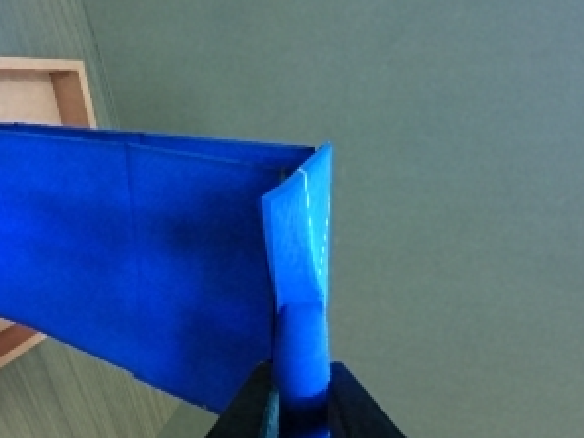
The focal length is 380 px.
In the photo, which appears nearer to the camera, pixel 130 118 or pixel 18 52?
pixel 18 52

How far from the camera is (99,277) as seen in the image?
219 millimetres

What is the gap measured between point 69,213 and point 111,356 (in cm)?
9.5

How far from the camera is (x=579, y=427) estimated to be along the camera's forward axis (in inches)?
15.35

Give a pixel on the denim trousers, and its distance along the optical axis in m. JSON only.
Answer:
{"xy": [142, 240], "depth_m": 0.199}

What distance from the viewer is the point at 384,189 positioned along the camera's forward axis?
359 millimetres

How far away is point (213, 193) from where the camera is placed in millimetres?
176

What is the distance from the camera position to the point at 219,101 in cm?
37.8

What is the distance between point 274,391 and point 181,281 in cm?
13.8

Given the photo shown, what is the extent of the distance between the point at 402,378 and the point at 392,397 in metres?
0.035

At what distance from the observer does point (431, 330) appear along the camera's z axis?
402 mm

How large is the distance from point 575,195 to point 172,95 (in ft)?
1.246

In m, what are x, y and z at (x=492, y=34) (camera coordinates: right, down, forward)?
(0.149, -0.139, 0.286)

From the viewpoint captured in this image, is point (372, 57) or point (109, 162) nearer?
point (109, 162)

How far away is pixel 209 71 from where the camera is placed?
1.213 ft

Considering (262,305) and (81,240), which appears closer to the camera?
(262,305)

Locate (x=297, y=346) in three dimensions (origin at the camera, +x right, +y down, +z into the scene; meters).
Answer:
(0.001, 0.026, 0.079)

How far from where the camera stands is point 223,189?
0.570ft
